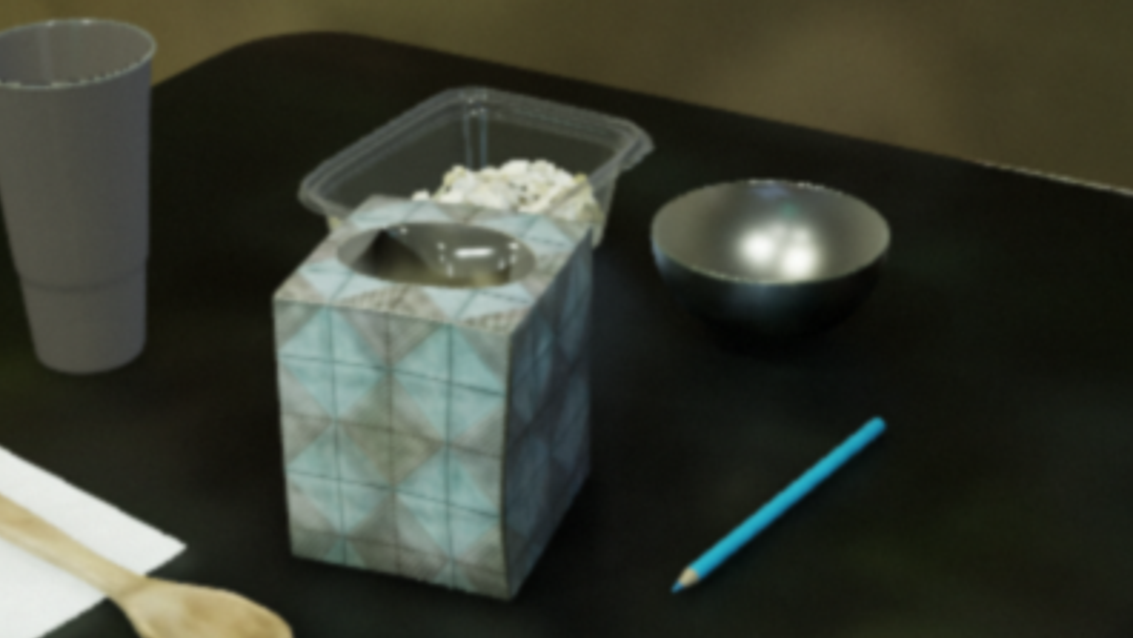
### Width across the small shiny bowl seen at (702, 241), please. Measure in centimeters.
about 11.4 cm

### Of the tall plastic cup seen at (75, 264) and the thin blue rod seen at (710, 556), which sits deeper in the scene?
the tall plastic cup

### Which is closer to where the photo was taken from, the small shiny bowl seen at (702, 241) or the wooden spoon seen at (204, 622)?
the wooden spoon

